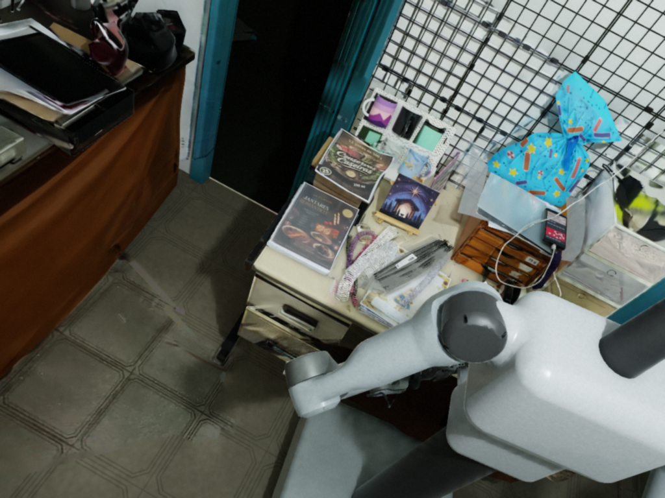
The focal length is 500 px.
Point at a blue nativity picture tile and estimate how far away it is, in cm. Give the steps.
Location: (402, 201)
Opposite edges: (389, 191), (429, 211)
Apparent span = √((429 - 389)² + (211 - 191)²) = 45 px
Real span ≈ 15.1 cm
Distance from the camera = focal length × real span / apparent span = 500 × 15.1 / 45 = 167.8 cm
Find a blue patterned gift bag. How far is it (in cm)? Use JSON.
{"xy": [563, 161], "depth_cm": 155.8}
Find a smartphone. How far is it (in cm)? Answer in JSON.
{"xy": [550, 227], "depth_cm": 159.5}
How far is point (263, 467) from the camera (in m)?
1.850
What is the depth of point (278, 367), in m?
2.101
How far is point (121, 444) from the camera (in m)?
1.759
